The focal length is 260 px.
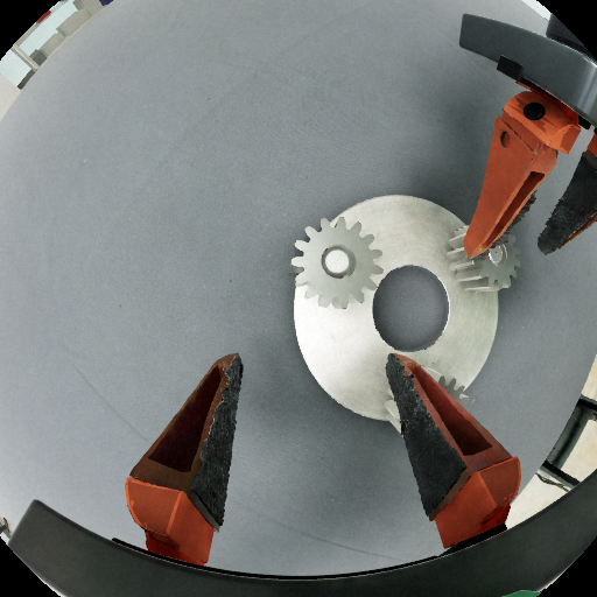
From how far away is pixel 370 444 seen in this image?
14.8 cm

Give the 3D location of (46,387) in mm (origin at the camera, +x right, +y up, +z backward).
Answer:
(-223, -79, -146)

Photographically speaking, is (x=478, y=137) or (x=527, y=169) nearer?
(x=527, y=169)

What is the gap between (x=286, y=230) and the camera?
150mm

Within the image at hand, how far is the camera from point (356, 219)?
142 millimetres

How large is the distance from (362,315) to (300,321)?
1.34 inches

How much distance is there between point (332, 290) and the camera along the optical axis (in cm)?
11.4

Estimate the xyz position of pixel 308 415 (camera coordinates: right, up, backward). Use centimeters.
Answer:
(0.6, -7.1, -14.8)

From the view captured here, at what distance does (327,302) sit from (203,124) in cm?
15.4

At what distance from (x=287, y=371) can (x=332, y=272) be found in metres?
0.066

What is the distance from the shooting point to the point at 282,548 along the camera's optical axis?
0.476 ft

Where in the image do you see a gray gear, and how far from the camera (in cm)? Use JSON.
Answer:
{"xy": [342, 290], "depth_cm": 11.4}

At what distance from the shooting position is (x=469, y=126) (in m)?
0.153

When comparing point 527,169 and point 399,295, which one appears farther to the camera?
point 399,295

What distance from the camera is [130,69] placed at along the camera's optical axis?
0.152 m

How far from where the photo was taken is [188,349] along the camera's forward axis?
14.8 cm

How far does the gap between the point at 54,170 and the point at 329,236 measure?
10.34 inches
